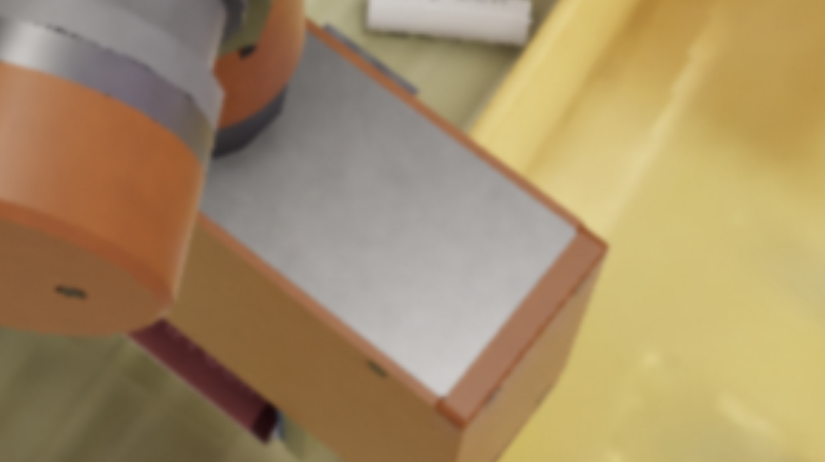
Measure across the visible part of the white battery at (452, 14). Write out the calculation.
True size: about 5.0 cm
Endpoints: (368, 6), (530, 22)
Apparent size = sqrt((530 - 368)^2 + (22 - 6)^2) = 163 px
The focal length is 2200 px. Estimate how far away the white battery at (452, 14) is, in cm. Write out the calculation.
Distance = focal length * true size / apparent size = 2200 * 5.0 / 163 = 67.5 cm
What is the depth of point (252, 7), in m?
0.267
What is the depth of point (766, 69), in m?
0.683
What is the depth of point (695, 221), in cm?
66.1
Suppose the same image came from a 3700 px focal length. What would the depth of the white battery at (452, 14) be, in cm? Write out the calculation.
Distance = focal length * true size / apparent size = 3700 * 5.0 / 163 = 113.5 cm
